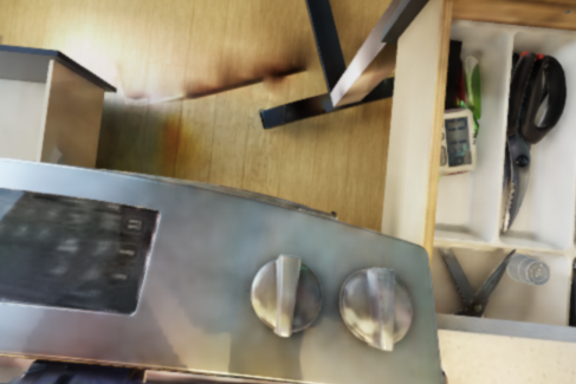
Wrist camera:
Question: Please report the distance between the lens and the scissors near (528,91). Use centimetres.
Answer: 37.1 cm.

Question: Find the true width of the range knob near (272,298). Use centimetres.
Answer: Somewhere near 5.3 cm.

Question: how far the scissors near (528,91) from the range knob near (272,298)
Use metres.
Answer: roughly 0.423 m

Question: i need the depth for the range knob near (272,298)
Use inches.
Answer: The range knob near (272,298) sits about 8.1 in away.

